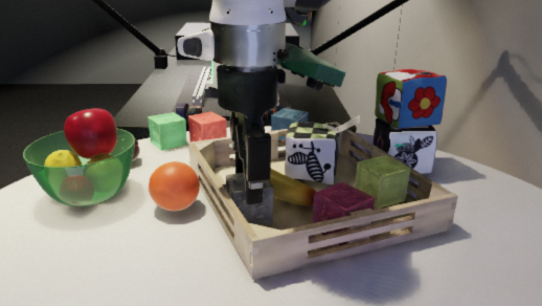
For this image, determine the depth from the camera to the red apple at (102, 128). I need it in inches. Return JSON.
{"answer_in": 24.9}

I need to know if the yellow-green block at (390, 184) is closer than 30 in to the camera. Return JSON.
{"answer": true}

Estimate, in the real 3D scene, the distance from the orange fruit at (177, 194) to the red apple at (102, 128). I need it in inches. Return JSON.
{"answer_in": 6.3}

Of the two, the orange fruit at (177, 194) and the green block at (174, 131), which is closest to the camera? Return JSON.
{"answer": "orange fruit"}

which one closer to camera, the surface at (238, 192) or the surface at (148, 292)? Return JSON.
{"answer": "surface at (148, 292)"}

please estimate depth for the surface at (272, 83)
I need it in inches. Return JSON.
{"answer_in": 20.3}

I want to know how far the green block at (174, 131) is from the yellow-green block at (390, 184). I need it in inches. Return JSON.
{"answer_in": 16.1}

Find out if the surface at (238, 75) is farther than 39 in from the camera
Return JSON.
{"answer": false}

